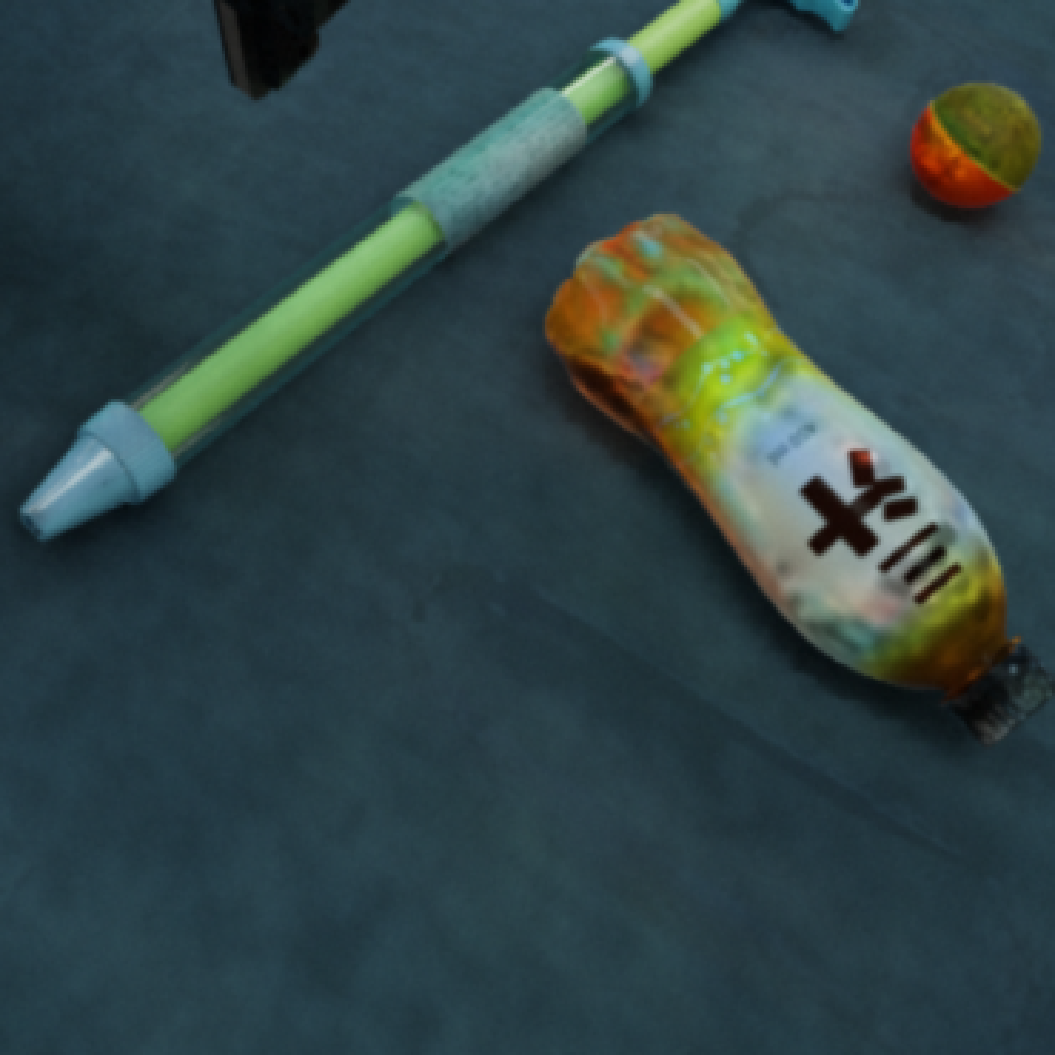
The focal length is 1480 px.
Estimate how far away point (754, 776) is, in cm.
45.8
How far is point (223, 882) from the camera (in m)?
0.42
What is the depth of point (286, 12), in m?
0.30
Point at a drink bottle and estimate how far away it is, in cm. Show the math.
Pixel: (882, 528)
Edge pixels: (591, 245), (983, 676)
Apparent size = √((983 − 591)² + (676 − 245)²) = 583 px
Physical size ≈ 18.0 cm
Depth = focal length × physical size ÷ apparent size = 1480 × 18.0 ÷ 583 = 45.7 cm
